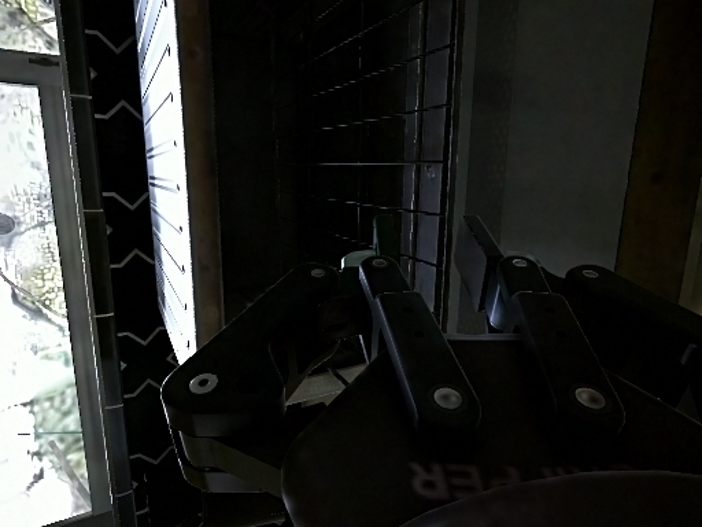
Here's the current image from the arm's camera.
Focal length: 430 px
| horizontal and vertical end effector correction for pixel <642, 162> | right: 11.0 cm; up: 1.7 cm |
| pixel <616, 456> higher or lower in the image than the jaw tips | lower |
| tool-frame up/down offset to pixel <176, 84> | up: 4.2 cm |
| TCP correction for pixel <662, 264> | right: 11.7 cm; down: 2.3 cm |
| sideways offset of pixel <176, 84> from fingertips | left: 13.6 cm |
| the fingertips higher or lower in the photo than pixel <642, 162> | lower |
